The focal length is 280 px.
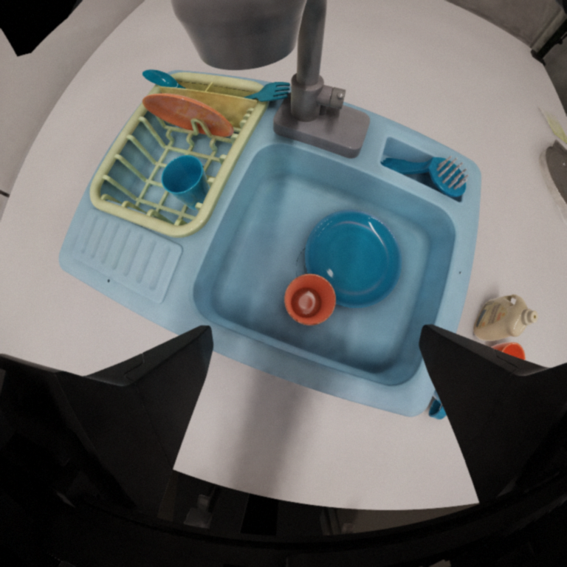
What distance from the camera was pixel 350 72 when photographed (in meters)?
0.353

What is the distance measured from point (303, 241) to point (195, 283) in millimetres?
119

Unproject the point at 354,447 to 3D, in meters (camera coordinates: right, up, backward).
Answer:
(0.085, -0.197, -0.286)

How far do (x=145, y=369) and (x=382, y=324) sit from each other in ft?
0.800

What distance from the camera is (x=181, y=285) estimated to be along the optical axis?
0.214 metres

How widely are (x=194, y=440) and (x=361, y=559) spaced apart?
334 mm

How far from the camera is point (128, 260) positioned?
0.707ft

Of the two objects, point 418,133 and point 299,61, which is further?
point 418,133

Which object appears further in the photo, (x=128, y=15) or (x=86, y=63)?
(x=128, y=15)

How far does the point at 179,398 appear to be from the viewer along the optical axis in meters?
0.078

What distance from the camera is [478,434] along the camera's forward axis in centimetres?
6.3

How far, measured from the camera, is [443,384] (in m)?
0.085

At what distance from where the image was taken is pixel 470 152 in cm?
33.3

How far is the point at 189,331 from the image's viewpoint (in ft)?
0.318

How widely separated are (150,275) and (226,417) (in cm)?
18.7

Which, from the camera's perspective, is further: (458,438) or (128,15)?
(128,15)

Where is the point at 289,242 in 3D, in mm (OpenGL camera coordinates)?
(6, 41, -278)

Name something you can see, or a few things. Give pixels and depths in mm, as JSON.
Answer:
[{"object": "soap bottle", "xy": [504, 318], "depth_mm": 242}, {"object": "orange cup", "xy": [306, 297], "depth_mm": 268}, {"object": "blue toy dish brush", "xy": [439, 167], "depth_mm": 215}, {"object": "yellow dish rack", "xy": [218, 95], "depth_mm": 231}, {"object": "blue plate", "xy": [365, 276], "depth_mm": 269}, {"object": "orange dish", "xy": [181, 113], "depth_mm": 236}]
